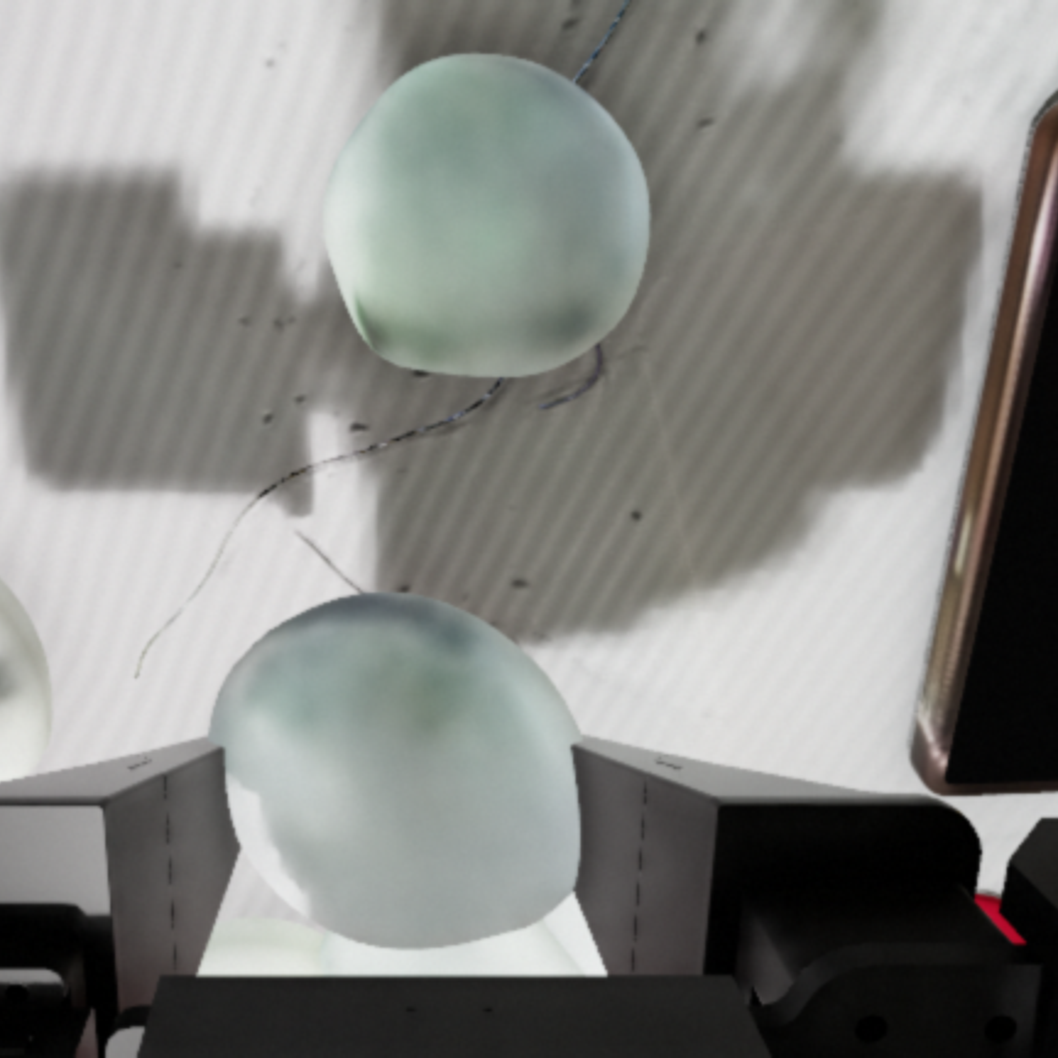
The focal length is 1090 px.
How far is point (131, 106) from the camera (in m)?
0.212
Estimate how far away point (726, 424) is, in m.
0.241
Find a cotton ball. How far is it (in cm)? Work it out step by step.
Location: (456, 829)
Edges: (395, 592), (395, 949)
Apparent size = 949 - 592 = 357 px
Actual size ≈ 5.6 cm
Distance from the camera = focal length * actual size / apparent size = 1090 * 5.6 / 357 = 17.1 cm
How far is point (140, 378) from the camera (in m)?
0.236
